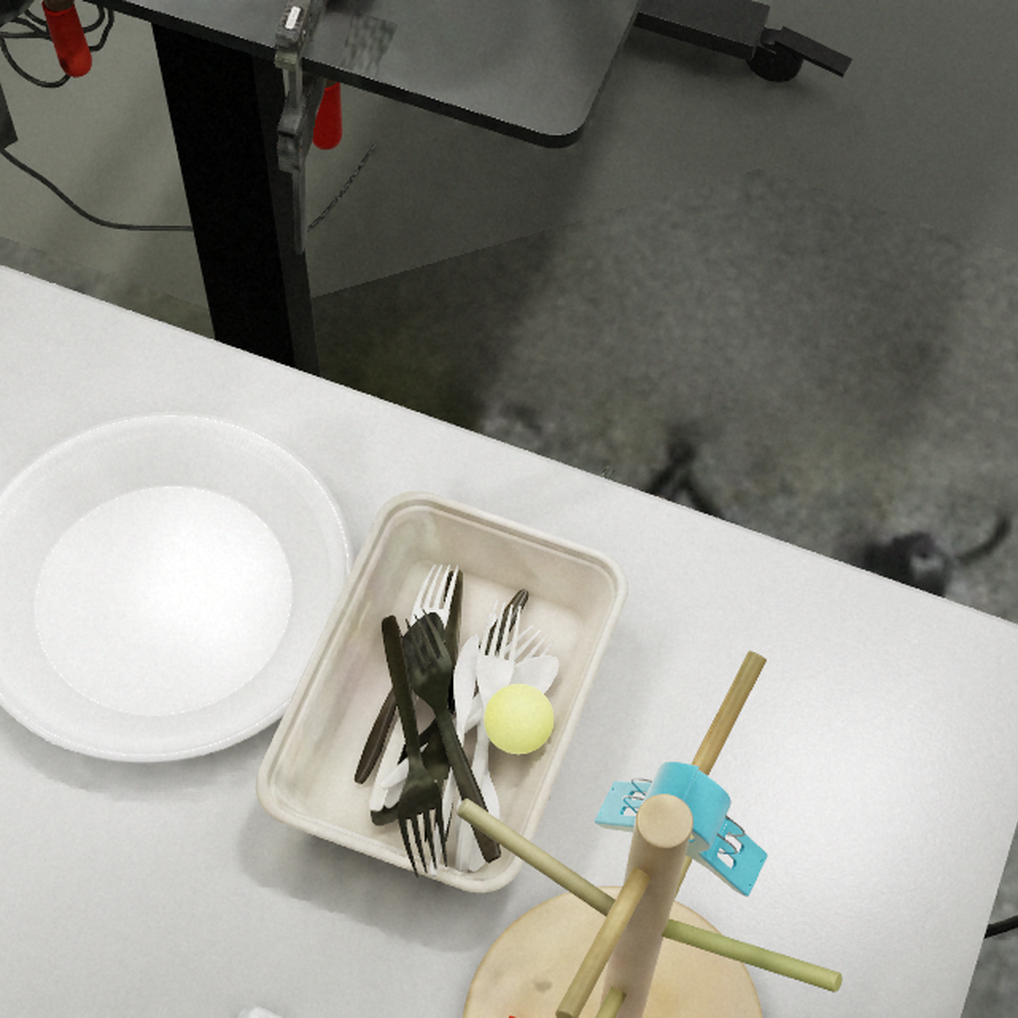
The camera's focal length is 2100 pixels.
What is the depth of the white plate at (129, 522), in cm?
130.2
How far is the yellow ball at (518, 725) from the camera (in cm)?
117.0
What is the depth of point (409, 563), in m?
1.265
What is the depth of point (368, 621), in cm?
123.1
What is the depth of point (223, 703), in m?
1.219
